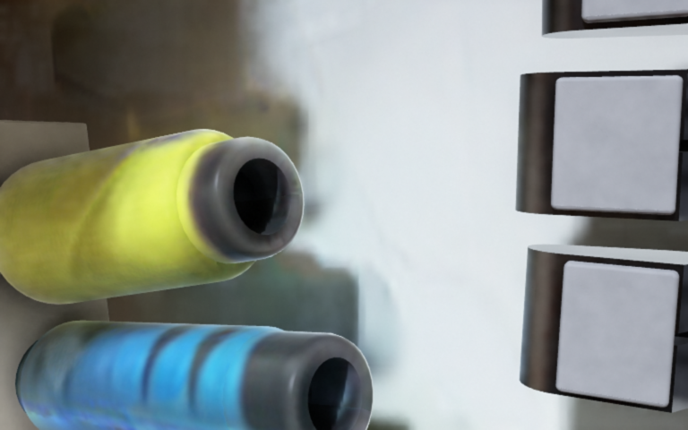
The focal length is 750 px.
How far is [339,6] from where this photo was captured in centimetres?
27.0

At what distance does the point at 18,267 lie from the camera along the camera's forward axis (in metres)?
0.262

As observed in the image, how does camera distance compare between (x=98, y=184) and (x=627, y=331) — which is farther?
(x=98, y=184)

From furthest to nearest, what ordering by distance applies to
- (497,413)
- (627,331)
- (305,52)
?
(305,52)
(497,413)
(627,331)

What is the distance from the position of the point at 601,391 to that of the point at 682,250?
66 mm

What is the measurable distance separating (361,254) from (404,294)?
23 millimetres

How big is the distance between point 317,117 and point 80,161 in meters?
0.085

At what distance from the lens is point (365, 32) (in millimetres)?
262

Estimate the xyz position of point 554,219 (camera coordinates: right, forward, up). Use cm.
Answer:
(6.1, 21.8, -0.1)

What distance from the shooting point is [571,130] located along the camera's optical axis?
0.484 ft

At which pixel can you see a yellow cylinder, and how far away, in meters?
[230,197], 0.202 meters

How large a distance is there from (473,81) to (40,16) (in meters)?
0.284

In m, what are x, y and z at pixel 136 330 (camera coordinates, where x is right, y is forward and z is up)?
(-0.068, 0.247, -0.038)

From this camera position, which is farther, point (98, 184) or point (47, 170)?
point (47, 170)

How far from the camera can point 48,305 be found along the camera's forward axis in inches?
11.49

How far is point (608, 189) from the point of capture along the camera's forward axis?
146 mm

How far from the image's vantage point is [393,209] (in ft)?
0.843

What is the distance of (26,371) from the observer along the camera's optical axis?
26.7cm
